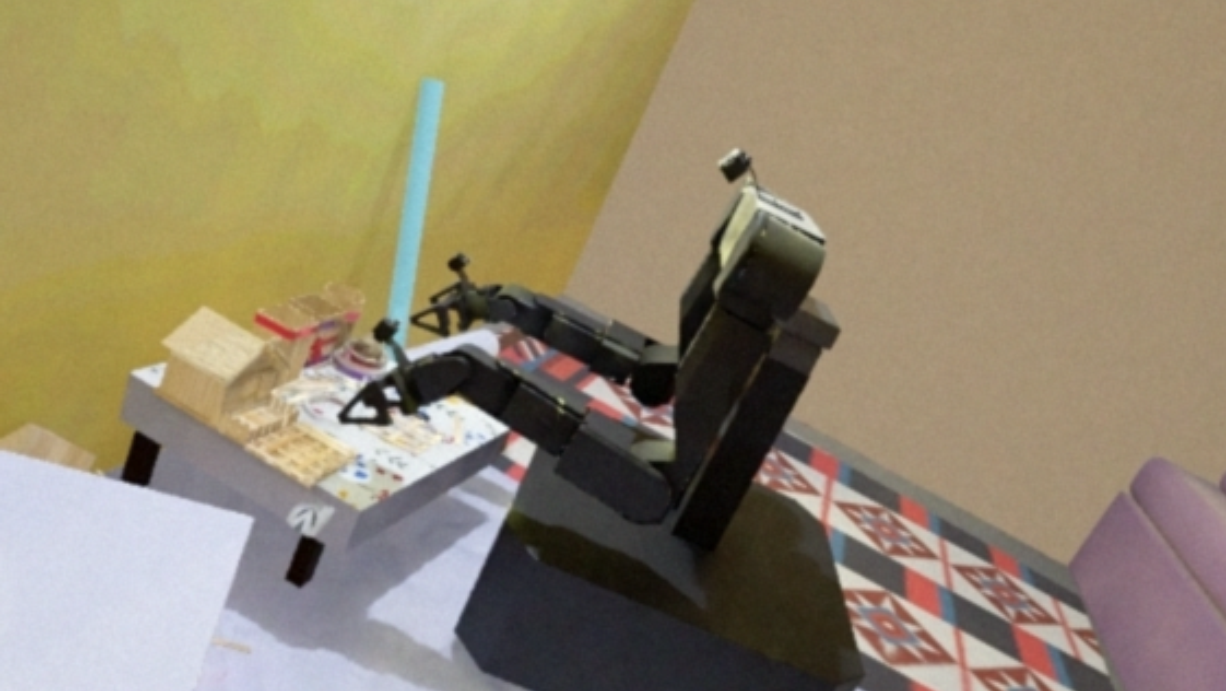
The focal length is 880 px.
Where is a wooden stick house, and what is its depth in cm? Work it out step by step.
Position in the image: (232, 375)
Opposite edges: (205, 421), (256, 337)
Span in pixels = √((256 - 205)² + (421 - 337)²) = 98 px
Real span ≈ 13.9 cm
Depth = focal length × real span / span in pixels = 880 × 13.9 / 98 = 124.8 cm
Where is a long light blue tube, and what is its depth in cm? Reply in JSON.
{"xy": [422, 167], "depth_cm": 166.0}
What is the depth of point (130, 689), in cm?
76.3
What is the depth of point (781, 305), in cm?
117.9
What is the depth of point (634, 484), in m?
1.242
